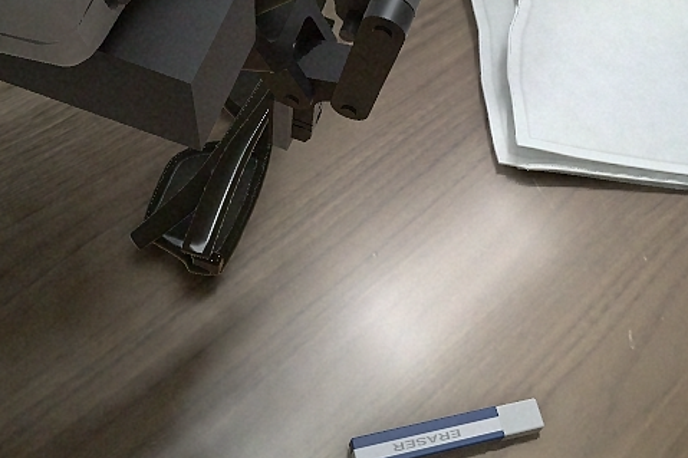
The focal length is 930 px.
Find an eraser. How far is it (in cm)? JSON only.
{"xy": [434, 444], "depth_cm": 34.8}
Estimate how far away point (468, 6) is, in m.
0.49
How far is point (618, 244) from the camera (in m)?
0.43
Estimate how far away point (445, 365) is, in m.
0.38
